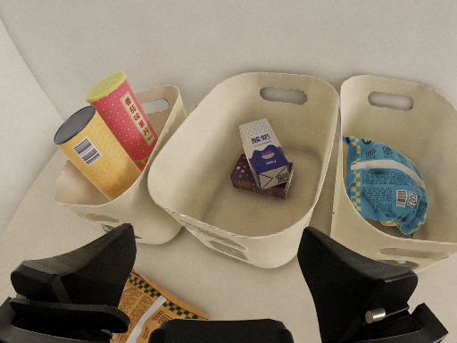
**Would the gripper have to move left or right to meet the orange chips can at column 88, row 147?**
left

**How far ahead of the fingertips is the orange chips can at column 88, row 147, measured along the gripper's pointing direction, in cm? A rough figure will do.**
12cm

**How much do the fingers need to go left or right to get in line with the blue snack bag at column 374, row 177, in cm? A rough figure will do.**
20cm right

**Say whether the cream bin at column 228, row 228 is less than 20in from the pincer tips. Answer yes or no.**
yes

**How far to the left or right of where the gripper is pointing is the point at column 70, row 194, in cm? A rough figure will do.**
24cm left

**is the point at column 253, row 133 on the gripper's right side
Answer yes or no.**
yes

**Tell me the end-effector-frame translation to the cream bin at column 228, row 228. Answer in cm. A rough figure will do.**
1cm right, 10cm down, 18cm forward

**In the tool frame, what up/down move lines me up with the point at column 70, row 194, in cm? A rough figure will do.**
5cm down

